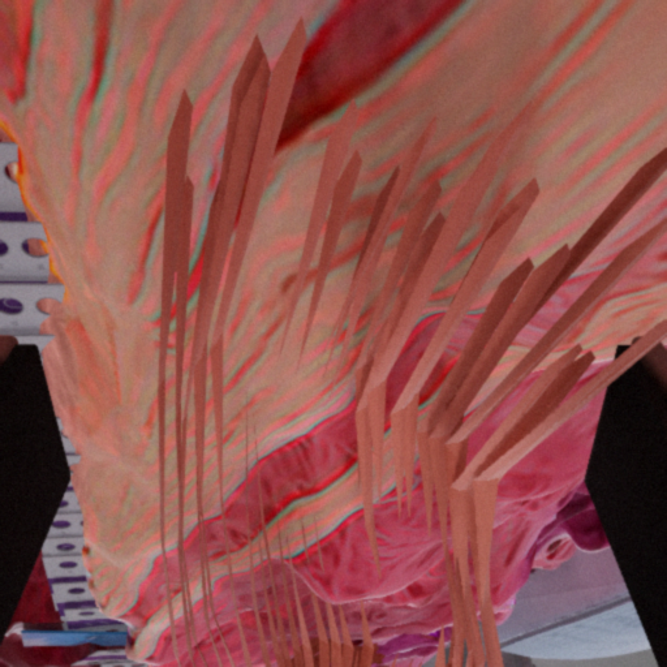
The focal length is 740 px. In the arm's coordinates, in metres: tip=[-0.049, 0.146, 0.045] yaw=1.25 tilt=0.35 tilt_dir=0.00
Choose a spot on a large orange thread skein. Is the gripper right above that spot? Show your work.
Large orange thread skein: pixel (530, 425)
Going straight down, the gripper lands at: (282, 86)
Error right in the picture ≈ 0.038 m
Error up in the picture ≈ -0.016 m
Picture right, in the arm's axes = (cos(yaw), sin(yaw)) = (cos(1.25), sin(1.25)) = (0.315, 0.949)
Picture up, in the arm's axes = (-sin(yaw), cos(yaw)) = (-0.949, 0.315)
Move = error right * picture right + error up * picture up = 0.038 * (0.315, 0.949) + (-0.016) * (-0.949, 0.315) = (0.027, 0.031) m
Target = tip + move = (-0.049, 0.146) + (0.027, 0.031) = (-0.022, 0.177) m
Distance to move = sqrt(0.027^2 + 0.031^2) = 0.041 m
Lined up (within 0.02 m)? 0.041 >= 0.02, so no
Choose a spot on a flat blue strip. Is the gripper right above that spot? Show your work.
Flat blue strip: pixel (33, 637)
Going straight down, the gripper lands at: (282, 86)
Error right in the picture ≈ -0.180 m
Error up in the picture ≈ -0.384 m
Picture right, in the arm's axes = (cos(yaw), sin(yaw)) = (cos(1.25), sin(1.25)) = (0.315, 0.949)
Picture up, in the arm's axes = (-sin(yaw), cos(yaw)) = (-0.949, 0.315)
Move = error right * picture right + error up * picture up = -0.180 * (0.315, 0.949) + (-0.384) * (-0.949, 0.315) = (0.308, -0.292) m
Target = tip + move = (-0.049, 0.146) + (0.308, -0.292) = (0.259, -0.146) m
Distance to move = sqrt(0.308^2 + (-0.292)^2) = 0.424 m
Lined up (within 0.02 m)? 0.424 >= 0.02, so no
